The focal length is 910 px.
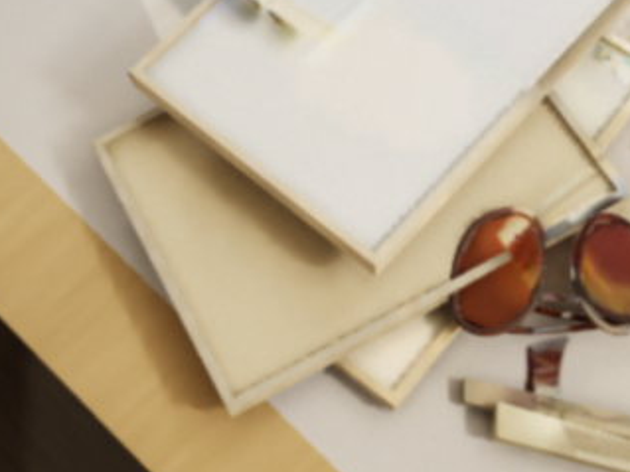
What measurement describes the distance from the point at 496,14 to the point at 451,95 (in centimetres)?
6.7

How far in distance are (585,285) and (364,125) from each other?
0.17m

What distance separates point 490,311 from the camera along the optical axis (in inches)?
22.80

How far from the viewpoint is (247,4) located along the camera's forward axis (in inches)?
24.94

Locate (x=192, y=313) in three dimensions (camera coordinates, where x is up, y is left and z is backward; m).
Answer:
(-0.051, 0.081, -0.594)

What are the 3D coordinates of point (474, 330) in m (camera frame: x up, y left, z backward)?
(-0.059, -0.098, -0.575)

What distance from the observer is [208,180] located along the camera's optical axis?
2.059 ft

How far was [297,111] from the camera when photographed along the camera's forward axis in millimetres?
599

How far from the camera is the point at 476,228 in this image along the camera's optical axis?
0.60m

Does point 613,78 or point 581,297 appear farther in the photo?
point 613,78

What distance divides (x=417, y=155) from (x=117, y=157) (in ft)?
0.69

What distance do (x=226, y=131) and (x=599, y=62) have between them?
266 millimetres

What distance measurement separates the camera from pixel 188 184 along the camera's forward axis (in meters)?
0.63

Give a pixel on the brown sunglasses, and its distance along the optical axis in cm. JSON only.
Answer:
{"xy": [603, 259], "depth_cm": 58.5}

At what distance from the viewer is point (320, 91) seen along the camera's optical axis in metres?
0.60

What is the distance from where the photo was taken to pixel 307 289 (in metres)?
0.59
